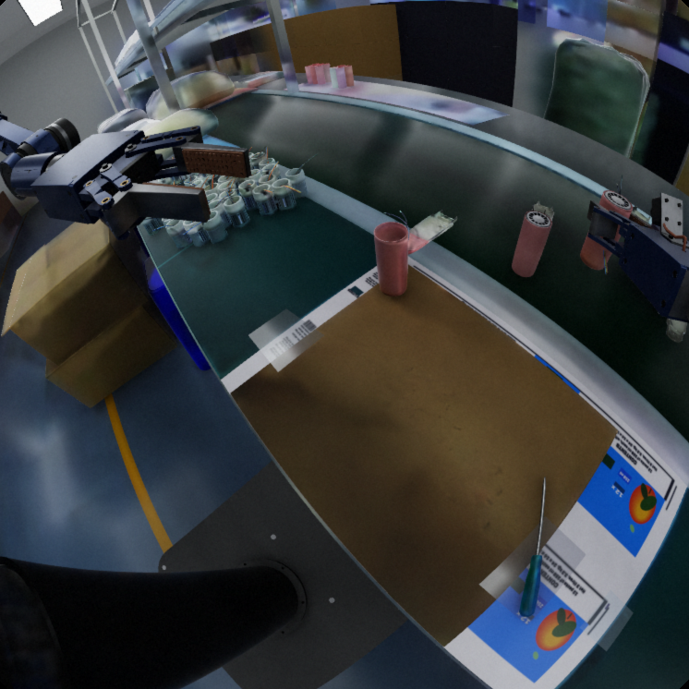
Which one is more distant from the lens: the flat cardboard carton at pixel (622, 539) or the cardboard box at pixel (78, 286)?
cardboard box
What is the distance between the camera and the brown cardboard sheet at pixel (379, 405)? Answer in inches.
13.5
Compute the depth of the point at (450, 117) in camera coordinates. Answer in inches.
30.5
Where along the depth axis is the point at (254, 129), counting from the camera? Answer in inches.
36.7
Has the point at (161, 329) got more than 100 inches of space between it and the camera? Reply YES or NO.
NO
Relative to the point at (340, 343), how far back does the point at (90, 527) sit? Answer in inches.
24.2
